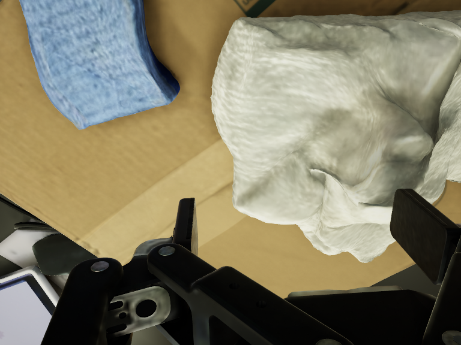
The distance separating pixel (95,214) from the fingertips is 7.2 in.
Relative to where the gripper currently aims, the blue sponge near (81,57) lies 4.1 in left and 2.2 in up.
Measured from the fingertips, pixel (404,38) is 4.5 in away.
